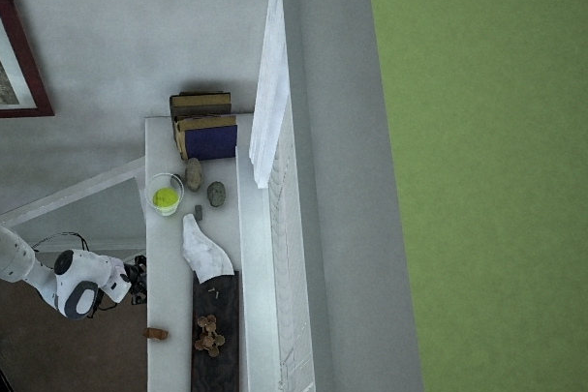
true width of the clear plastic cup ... 0.1 metres.
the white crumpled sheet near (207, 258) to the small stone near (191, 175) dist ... 0.2 metres.
